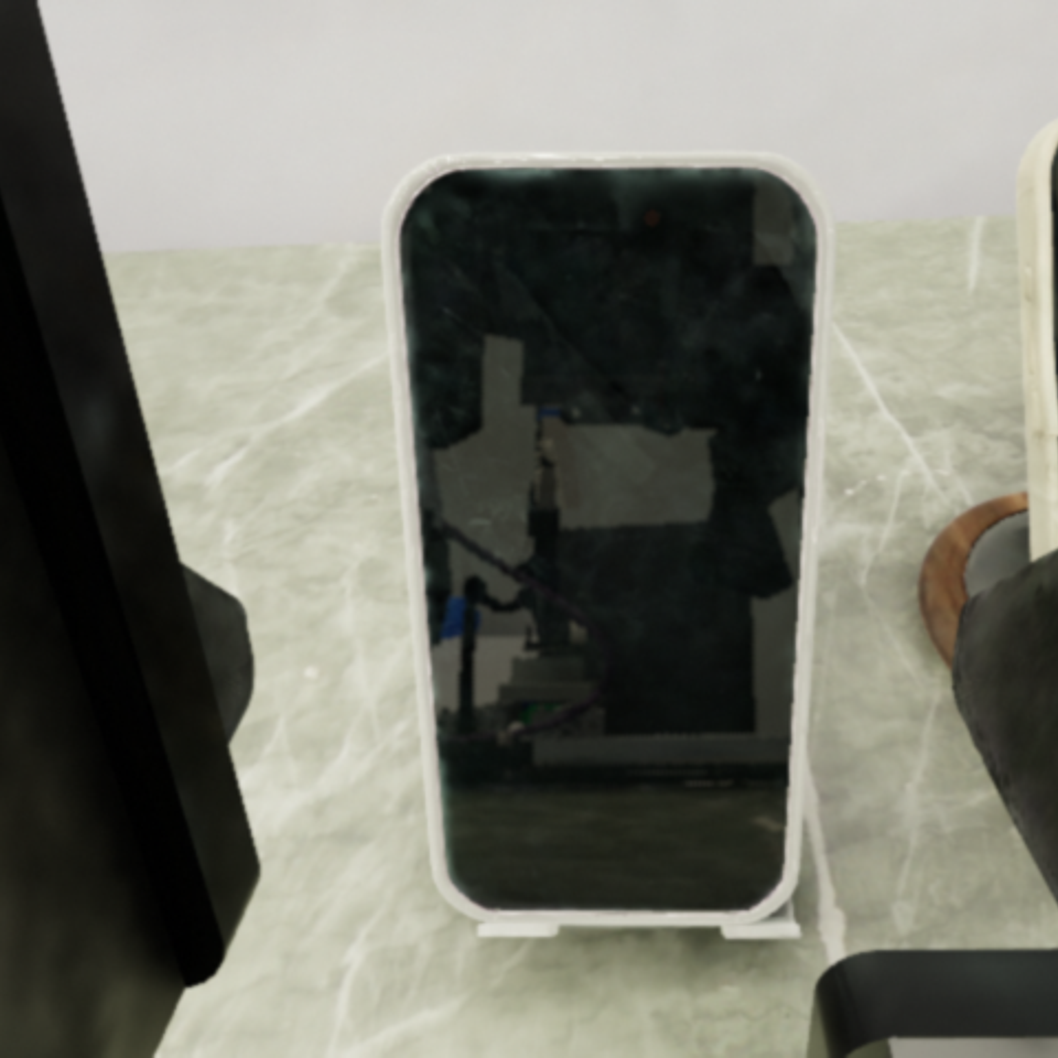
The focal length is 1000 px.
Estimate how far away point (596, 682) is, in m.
0.19
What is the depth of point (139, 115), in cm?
42.8
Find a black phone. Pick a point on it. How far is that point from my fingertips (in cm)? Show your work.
Where the fingertips would meet: pixel (606, 587), depth ~ 11.9 cm
Black phone: pixel (660, 400), depth ~ 17.5 cm
Ahead = object depth - fingertip depth = 17.5 - 11.9 = 5.6 cm
Right of the fingertips ~ 0.8 cm
Down from the fingertips ~ -2.9 cm
Total distance = sqrt(ahead**2 + right**2 + down**2) = sqrt(5.6**2 + 0.8**2 + (-2.9)**2) = 6.4 cm
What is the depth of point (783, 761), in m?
0.20
